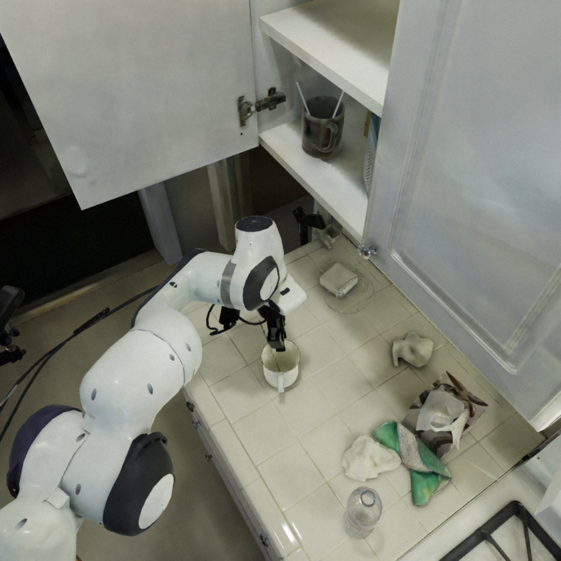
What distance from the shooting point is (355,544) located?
0.962 meters

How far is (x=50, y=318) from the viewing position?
242.0 cm

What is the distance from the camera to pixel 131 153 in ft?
2.894

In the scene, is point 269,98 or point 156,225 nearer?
point 269,98

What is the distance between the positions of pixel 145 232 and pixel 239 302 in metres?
2.071

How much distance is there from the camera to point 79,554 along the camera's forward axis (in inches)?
69.76

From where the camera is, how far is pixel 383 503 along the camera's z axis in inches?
39.69

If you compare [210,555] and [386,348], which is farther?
[210,555]

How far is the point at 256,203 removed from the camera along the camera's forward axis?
2.908m

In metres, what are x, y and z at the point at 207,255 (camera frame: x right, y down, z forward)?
(-0.133, -0.047, 0.893)

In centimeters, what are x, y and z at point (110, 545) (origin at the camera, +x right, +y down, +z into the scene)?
(-62.4, 97.5, 178.9)

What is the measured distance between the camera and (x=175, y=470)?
6.399ft

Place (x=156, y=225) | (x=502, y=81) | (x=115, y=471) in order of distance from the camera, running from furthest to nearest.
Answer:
(x=156, y=225), (x=115, y=471), (x=502, y=81)

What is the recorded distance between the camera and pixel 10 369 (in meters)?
2.247

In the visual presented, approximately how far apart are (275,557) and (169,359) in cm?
84.3

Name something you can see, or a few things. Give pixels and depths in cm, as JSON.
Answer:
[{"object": "clear plastic bottle", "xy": [358, 521], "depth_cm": 85.2}, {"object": "crumpled white tissue", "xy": [362, 467], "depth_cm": 104.0}, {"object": "green grey cloth", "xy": [425, 459], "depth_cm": 103.0}, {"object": "grate", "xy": [507, 514], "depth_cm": 99.8}]

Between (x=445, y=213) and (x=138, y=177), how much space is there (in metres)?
0.587

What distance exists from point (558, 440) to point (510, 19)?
2.509 ft
